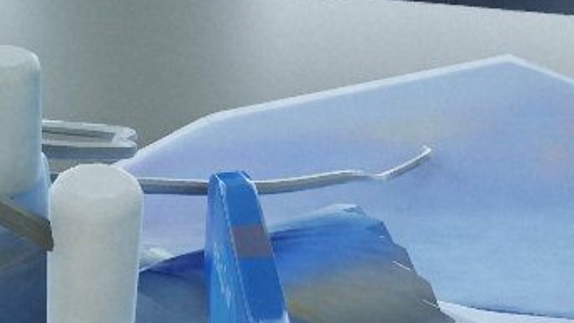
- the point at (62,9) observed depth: 52 cm
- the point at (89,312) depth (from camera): 9 cm
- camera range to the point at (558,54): 47 cm
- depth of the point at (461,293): 27 cm
